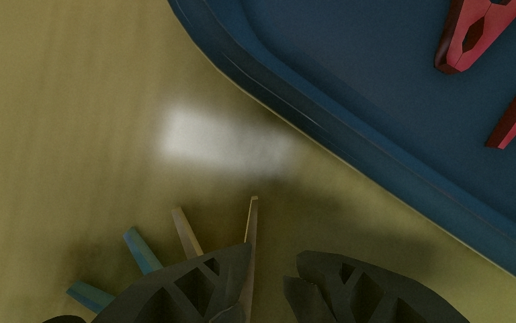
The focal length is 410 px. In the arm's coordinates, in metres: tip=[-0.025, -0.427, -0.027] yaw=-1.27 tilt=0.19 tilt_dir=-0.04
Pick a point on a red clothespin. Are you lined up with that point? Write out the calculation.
Red clothespin: pixel (464, 18)
Spot straight below the gripper: (265, 242)
Error right in the picture ≈ 0.063 m
Error up in the picture ≈ 0.080 m
Picture right, in the arm's axes = (cos(yaw), sin(yaw)) = (cos(-1.27), sin(-1.27)) = (0.296, -0.955)
Picture up, in the arm's axes = (-sin(yaw), cos(yaw)) = (0.955, 0.296)
Move = error right × picture right + error up × picture up = 0.063 × (0.296, -0.955) + 0.080 × (0.955, 0.296) = (0.095, -0.036) m
Target = tip + move = (-0.025, -0.427) + (0.095, -0.036) = (0.070, -0.463) m
Length of the move = √(0.095² + (-0.036)²) = 0.102 m
Lined up (within 0.02 m)? 0.102 ≥ 0.02, so no
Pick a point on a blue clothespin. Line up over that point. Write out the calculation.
Blue clothespin: pixel (100, 298)
Spot straight below the gripper: (265, 242)
Error right in the picture ≈ -0.058 m
Error up in the picture ≈ -0.020 m
Picture right, in the arm's axes = (cos(yaw), sin(yaw)) = (cos(-1.27), sin(-1.27)) = (0.296, -0.955)
Picture up, in the arm's axes = (-sin(yaw), cos(yaw)) = (0.955, 0.296)
Move = error right × picture right + error up × picture up = -0.058 × (0.296, -0.955) + (-0.020) × (0.955, 0.296) = (-0.036, 0.049) m
Target = tip + move = (-0.025, -0.427) + (-0.036, 0.049) = (-0.061, -0.378) m
Length of the move = √((-0.036)² + 0.049²) = 0.061 m
Lined up to begin with (within 0.02 m)? 0.061 ≥ 0.02, so no
